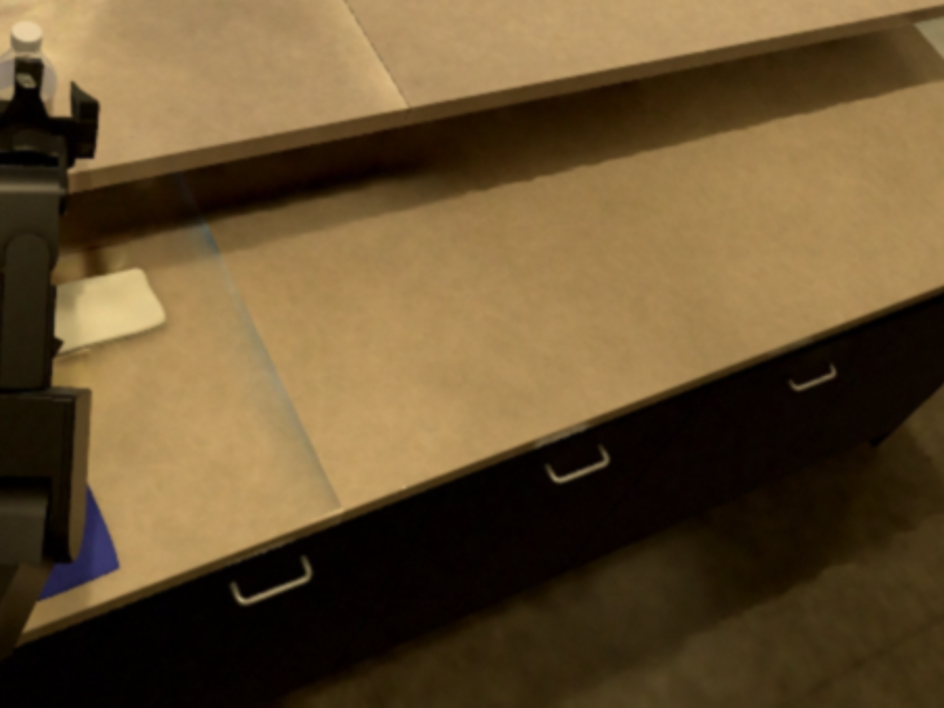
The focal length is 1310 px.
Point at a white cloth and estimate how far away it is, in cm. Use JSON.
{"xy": [90, 320], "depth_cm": 166.7}
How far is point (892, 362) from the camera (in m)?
2.466
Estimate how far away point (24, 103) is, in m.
1.299
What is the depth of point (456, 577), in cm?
214.3
